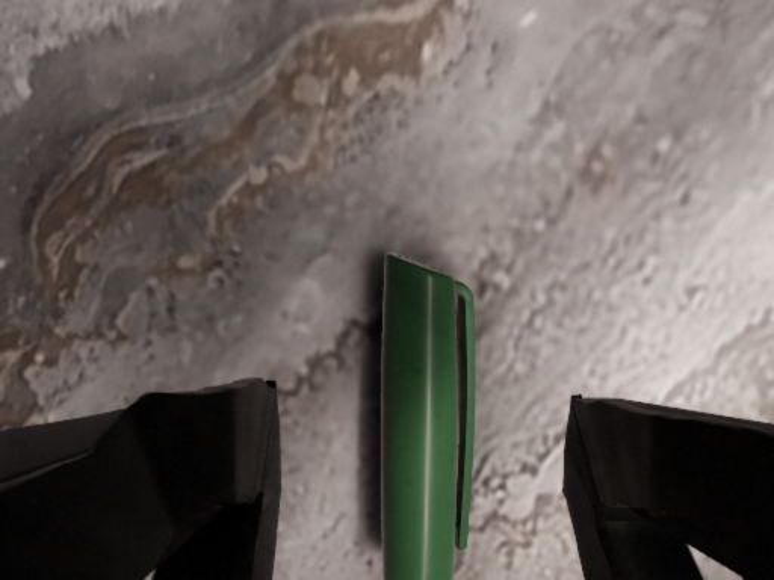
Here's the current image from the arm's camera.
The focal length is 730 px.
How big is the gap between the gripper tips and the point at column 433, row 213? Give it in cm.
5.0 cm

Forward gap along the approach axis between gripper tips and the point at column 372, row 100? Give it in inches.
1.9 in

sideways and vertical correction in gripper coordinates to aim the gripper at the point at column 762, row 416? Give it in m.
right 0.064 m, down 0.018 m

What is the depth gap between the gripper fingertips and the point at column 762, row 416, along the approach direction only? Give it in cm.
4.2 cm

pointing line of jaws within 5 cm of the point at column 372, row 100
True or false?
true

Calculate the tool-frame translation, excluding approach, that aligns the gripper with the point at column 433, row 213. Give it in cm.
right 0.4 cm, up 1.9 cm

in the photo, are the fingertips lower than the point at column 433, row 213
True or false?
true

